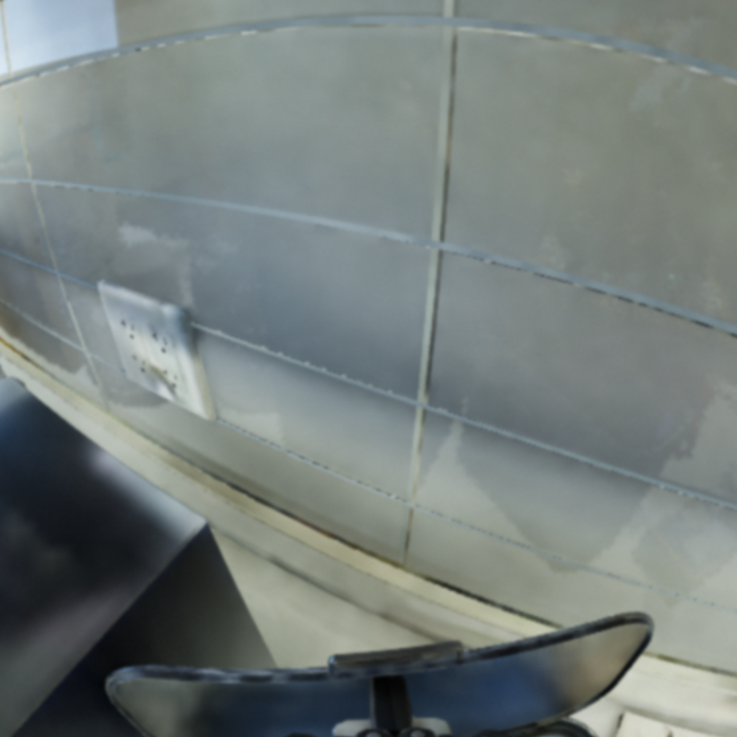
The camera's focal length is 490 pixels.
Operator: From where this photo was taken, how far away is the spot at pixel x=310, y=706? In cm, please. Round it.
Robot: ~16 cm
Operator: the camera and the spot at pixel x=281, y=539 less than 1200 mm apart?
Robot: Yes
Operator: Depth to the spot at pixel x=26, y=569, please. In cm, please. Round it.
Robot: ~16 cm
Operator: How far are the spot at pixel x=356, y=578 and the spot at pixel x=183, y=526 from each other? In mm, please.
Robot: ~289 mm
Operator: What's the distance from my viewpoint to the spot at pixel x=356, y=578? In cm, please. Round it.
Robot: ~44 cm
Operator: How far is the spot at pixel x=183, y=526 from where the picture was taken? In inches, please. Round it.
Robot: ~8 in
